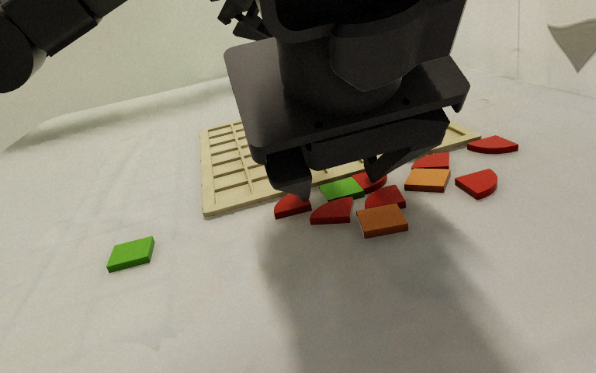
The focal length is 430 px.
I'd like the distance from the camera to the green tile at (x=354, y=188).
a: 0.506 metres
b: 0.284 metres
b
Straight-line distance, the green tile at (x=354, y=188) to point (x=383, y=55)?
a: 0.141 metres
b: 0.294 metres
a
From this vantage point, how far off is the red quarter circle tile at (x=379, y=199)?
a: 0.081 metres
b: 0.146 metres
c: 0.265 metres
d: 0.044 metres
c
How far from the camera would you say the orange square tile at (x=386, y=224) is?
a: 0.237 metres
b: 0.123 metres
a
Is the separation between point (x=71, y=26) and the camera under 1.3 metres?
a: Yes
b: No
a
